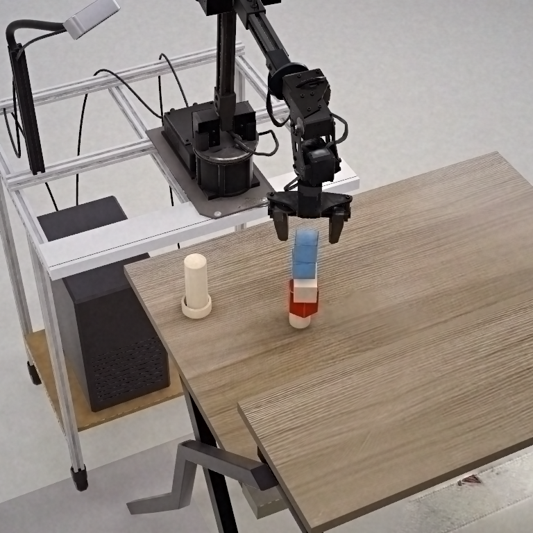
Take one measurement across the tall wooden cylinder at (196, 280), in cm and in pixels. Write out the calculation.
True size ≈ 2.9 cm
Edges: (185, 281), (207, 280)
Size in pixels = √((207 - 185)² + (281 - 280)²) = 22 px
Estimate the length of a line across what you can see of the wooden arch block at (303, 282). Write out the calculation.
True size ≈ 3.0 cm
Edges: (293, 282), (317, 282)
Size in pixels = 317 - 293 = 24 px
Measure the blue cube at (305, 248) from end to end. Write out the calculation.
True size ≈ 4.1 cm
Edges: (305, 262), (307, 229)
Size in pixels = √((307 - 305)² + (262 - 229)²) = 33 px
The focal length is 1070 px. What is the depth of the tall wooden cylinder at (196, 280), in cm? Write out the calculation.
Distance from the camera = focal length × true size / size in pixels = 1070 × 2.9 / 22 = 141.0 cm
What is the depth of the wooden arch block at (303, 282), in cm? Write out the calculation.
Distance from the camera = focal length × true size / size in pixels = 1070 × 3.0 / 24 = 133.8 cm
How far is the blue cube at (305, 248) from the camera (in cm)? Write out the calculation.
Distance from the camera = focal length × true size / size in pixels = 1070 × 4.1 / 33 = 132.9 cm
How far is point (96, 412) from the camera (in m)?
2.02
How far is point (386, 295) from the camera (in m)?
1.48
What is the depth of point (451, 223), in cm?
159.0
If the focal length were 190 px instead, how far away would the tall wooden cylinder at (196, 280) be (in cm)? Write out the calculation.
Distance from the camera = focal length × true size / size in pixels = 190 × 2.9 / 22 = 25.0 cm
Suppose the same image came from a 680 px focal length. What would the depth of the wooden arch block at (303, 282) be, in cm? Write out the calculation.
Distance from the camera = focal length × true size / size in pixels = 680 × 3.0 / 24 = 85.0 cm
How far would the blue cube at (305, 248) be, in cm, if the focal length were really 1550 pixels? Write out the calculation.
Distance from the camera = focal length × true size / size in pixels = 1550 × 4.1 / 33 = 192.6 cm
